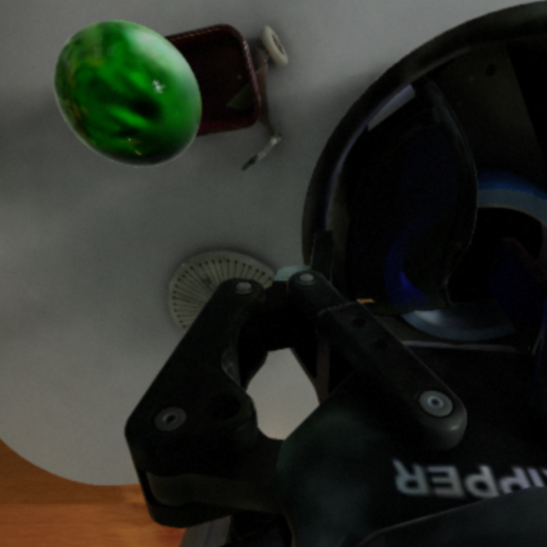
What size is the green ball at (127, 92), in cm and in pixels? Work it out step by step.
True span ≈ 6.0 cm
Endpoints: (81, 140), (174, 46)
Apparent span = √((174 − 81)² + (140 − 46)²) = 132 px
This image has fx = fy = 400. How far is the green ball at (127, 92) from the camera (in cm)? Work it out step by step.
Distance = focal length × true span / apparent span = 400 × 6.0 / 132 = 18.2 cm
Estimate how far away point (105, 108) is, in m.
0.169
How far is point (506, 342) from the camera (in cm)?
22.5
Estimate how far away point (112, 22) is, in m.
0.172
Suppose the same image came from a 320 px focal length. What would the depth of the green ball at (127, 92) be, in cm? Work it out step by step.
Distance = focal length × true span / apparent span = 320 × 6.0 / 132 = 14.5 cm
